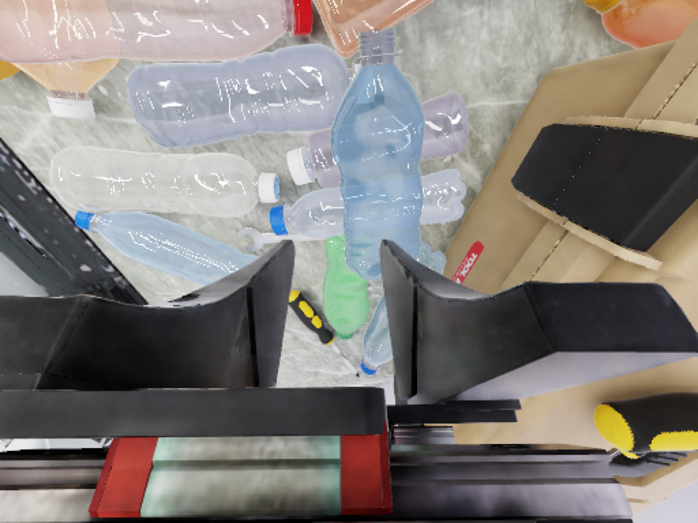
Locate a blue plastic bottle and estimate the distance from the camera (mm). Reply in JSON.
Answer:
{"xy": [383, 117], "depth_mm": 206}

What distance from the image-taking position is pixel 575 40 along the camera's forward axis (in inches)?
10.15

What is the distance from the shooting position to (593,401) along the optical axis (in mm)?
179

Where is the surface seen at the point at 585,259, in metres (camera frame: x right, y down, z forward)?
(0.134, -0.001, 0.156)

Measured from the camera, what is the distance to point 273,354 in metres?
0.117

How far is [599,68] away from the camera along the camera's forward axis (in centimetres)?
20.0

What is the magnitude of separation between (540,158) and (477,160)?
0.120 meters

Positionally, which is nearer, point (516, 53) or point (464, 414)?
point (464, 414)

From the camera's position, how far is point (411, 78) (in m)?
0.271

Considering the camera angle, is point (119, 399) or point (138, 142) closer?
point (119, 399)

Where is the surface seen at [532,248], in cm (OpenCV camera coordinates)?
(12.6, -0.9, 19.0)

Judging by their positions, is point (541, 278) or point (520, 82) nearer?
point (541, 278)

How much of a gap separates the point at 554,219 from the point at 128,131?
1.302ft

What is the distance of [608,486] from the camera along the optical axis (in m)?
0.032

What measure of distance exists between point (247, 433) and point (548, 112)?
319mm

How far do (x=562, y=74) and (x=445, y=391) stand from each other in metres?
0.303

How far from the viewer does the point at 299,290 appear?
40.0 cm

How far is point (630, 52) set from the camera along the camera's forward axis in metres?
0.181
